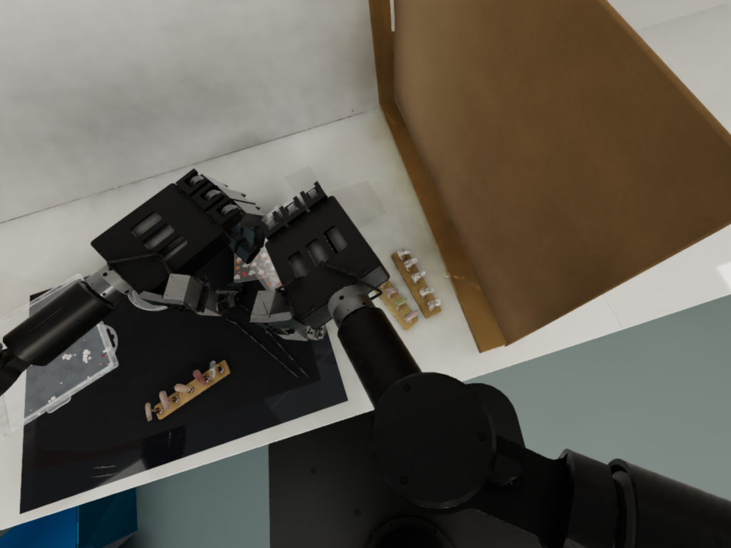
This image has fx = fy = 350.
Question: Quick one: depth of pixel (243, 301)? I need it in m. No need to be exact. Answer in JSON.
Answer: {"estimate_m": 0.54}

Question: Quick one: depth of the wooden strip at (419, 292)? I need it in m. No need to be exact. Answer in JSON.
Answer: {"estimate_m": 0.52}

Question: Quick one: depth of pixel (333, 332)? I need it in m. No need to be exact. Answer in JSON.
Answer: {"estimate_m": 0.51}

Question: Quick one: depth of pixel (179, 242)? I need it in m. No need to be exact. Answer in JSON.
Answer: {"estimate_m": 0.44}

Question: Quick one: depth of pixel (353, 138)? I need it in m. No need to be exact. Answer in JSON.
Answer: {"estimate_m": 0.64}

